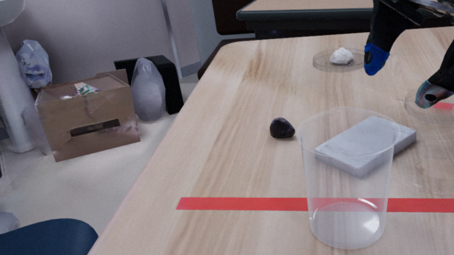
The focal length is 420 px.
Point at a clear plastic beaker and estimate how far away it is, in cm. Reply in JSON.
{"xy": [365, 151], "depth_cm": 36.1}
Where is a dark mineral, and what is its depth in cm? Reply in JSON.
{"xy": [277, 130], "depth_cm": 50.5}
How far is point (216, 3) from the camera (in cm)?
179.0
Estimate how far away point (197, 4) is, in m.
2.152
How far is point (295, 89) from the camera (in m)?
0.634
